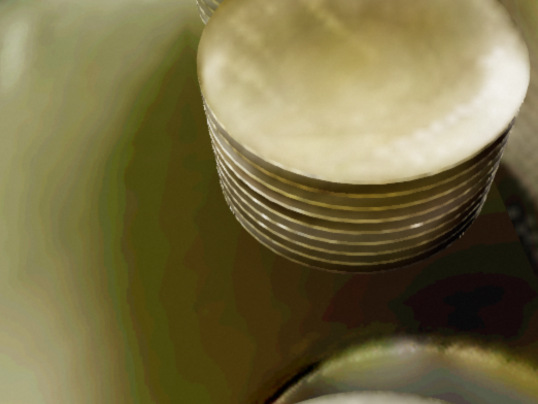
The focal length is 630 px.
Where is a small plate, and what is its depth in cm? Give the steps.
Location: (277, 82)
Opposite edges: (197, 68), (529, 68)
Size in pixels = 529 - 197 = 332 px
True size: about 13.6 cm
Distance = focal length * true size / size in pixels = 630 * 13.6 / 332 = 25.8 cm
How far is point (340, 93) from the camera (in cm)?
26.6
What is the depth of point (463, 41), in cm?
27.4
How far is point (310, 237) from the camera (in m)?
0.262
